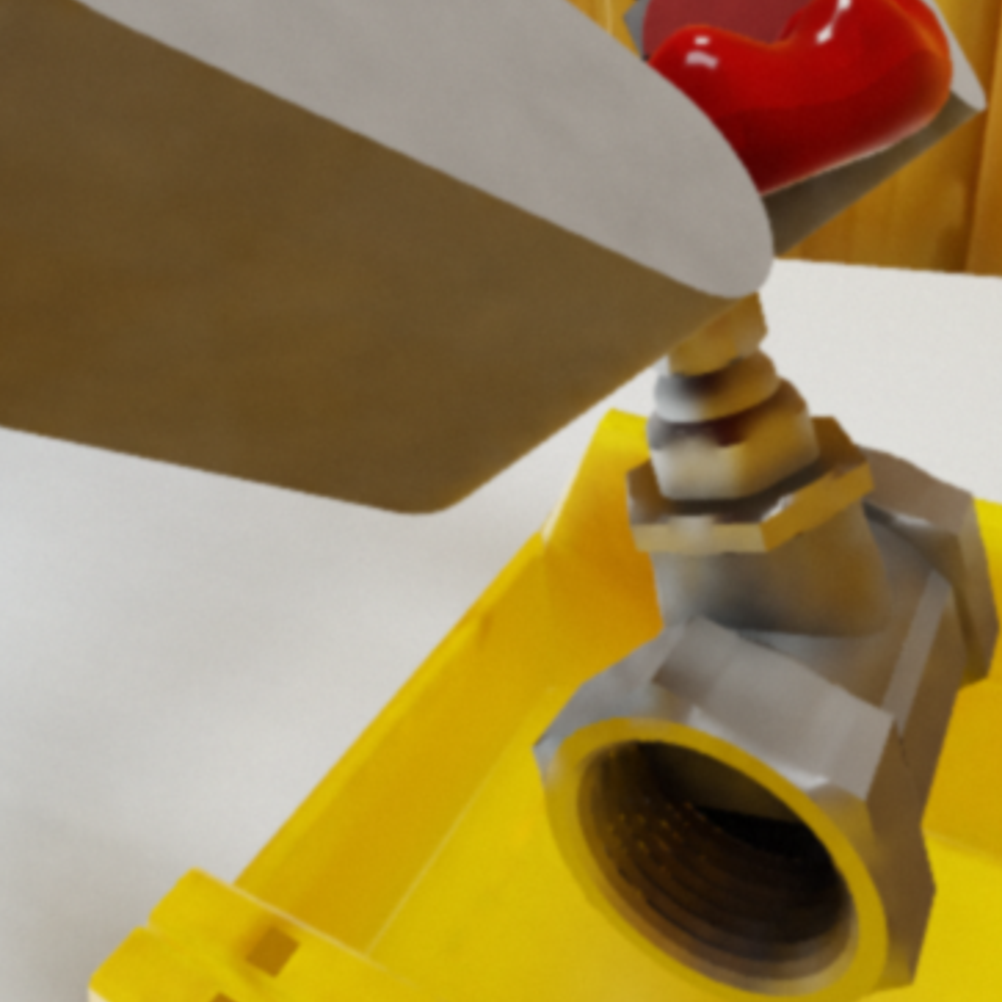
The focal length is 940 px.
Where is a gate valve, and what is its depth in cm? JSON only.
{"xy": [804, 655], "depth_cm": 10.1}
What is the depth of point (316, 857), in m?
0.16
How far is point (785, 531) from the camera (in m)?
0.10
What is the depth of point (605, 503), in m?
0.20
